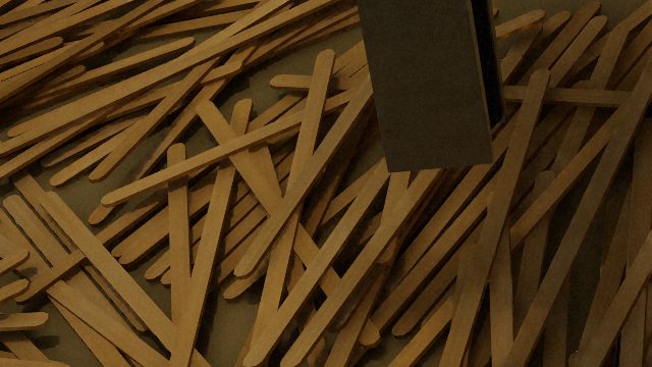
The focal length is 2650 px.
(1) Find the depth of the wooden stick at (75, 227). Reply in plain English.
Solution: Looks like 75.6 centimeters.
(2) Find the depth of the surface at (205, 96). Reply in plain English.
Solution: Looks like 79.1 centimeters.
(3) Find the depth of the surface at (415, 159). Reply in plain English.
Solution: Looks like 59.6 centimeters.
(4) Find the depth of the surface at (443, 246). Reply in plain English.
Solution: Looks like 69.6 centimeters.
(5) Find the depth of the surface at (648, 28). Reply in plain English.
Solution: Looks like 74.7 centimeters.
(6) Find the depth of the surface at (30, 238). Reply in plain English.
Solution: Looks like 76.8 centimeters.
